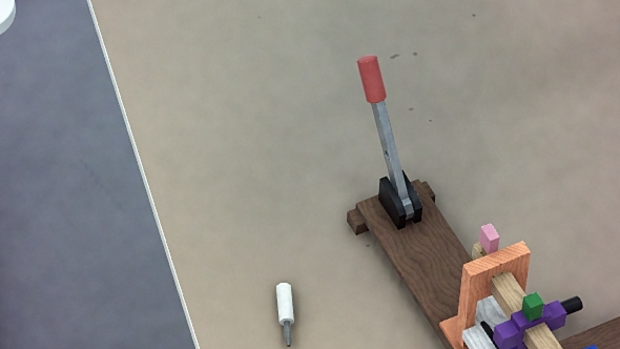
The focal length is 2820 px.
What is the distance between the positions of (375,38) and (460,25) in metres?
0.099

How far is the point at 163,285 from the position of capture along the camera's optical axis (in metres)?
4.086

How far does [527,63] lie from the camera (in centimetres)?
317.4

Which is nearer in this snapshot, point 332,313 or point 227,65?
point 332,313

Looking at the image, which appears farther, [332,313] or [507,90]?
[507,90]

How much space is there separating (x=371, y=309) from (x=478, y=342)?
16.5 cm

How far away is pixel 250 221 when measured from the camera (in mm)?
3027

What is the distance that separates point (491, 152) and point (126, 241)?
114.8 centimetres

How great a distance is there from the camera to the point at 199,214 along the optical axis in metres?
3.031

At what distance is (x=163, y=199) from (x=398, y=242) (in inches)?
10.38

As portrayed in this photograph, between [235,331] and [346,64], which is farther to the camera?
[346,64]

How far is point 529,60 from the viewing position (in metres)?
3.177

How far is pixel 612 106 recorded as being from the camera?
10.294ft

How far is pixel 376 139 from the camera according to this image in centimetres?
310.1

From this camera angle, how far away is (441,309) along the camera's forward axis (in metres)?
2.928

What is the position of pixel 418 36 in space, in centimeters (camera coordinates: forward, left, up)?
(319.6, -12.3, 15.7)

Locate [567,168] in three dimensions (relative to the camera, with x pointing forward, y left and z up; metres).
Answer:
(3.082, -0.282, 0.006)
